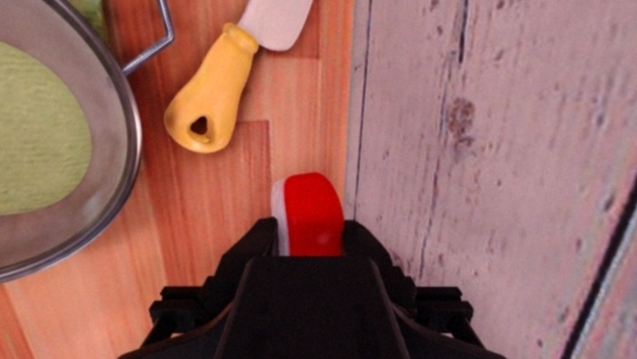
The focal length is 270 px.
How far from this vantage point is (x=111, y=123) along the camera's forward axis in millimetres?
96

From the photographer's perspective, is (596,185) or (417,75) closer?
(596,185)

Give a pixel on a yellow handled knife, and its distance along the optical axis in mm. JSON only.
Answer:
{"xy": [265, 24], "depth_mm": 117}

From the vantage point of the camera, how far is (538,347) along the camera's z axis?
87 millimetres

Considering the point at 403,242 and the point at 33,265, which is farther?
the point at 403,242

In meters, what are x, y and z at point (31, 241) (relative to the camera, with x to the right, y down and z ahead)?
(-0.099, 0.021, 0.089)

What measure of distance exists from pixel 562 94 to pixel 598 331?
6.2 centimetres

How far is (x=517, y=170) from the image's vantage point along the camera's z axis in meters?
0.084

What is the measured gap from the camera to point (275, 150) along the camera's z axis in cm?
14.6

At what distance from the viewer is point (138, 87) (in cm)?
10.9

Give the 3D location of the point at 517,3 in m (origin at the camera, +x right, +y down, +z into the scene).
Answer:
(0.056, -0.051, 0.078)

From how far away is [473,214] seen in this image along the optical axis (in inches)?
3.90

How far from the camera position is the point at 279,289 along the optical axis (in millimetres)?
48

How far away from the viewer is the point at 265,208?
15.4cm

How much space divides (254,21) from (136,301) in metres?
0.149

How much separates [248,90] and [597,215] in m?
0.131

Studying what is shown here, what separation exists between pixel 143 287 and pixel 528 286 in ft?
0.539

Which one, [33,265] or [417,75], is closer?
[33,265]
